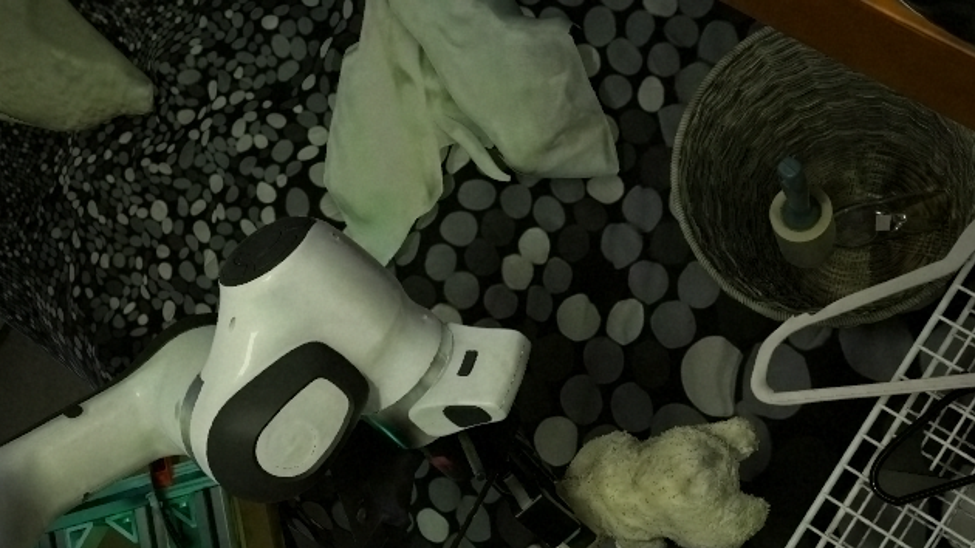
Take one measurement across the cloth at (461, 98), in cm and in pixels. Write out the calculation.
Actual span ≈ 31.3 cm
Opposite edges: (326, 152), (578, 53)
Span in the image = √((578 − 326)² + (152 − 53)²) = 271 px
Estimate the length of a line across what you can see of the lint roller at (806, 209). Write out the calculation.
Actual span ≈ 6.2 cm
Opposite edges: (770, 222), (830, 202)
Span in the image = √((830 − 770)² + (222 − 202)²) = 63 px
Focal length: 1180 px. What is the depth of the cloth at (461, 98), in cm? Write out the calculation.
Distance from the camera = focal length × actual span / span in the image = 1180 × 31.3 / 271 = 136.3 cm
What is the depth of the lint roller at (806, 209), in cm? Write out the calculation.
Distance from the camera = focal length × actual span / span in the image = 1180 × 6.2 / 63 = 116.1 cm
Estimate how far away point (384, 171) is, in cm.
135.2
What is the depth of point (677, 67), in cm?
134.4
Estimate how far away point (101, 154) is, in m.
1.521
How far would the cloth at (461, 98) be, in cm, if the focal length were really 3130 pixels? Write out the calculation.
Distance from the camera = focal length × actual span / span in the image = 3130 × 31.3 / 271 = 361.5 cm
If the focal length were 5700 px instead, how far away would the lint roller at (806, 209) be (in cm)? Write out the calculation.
Distance from the camera = focal length × actual span / span in the image = 5700 × 6.2 / 63 = 561.0 cm
